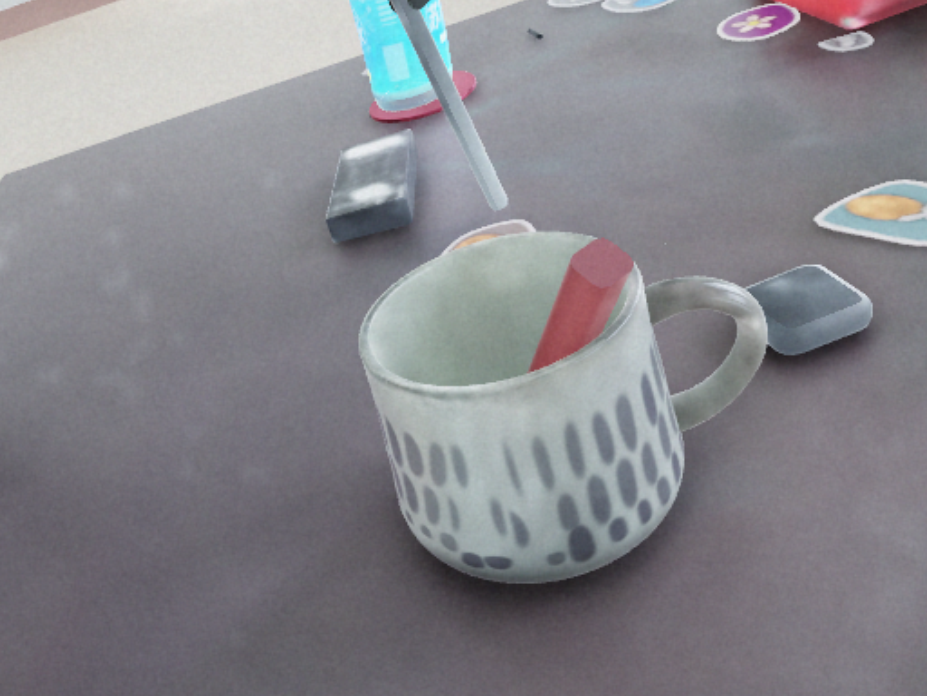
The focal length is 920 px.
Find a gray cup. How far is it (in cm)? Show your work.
Location: (527, 443)
Edge pixels: (385, 446), (765, 346)
Apparent size = sqrt((765 - 385)^2 + (446 - 346)^2) = 393 px
True size: about 13.4 cm
Distance from the camera = focal length * true size / apparent size = 920 * 13.4 / 393 = 31.4 cm
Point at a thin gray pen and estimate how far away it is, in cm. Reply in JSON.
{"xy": [448, 89], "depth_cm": 28.3}
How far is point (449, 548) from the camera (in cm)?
32.9
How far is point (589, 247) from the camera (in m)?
0.27
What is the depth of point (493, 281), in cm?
35.8
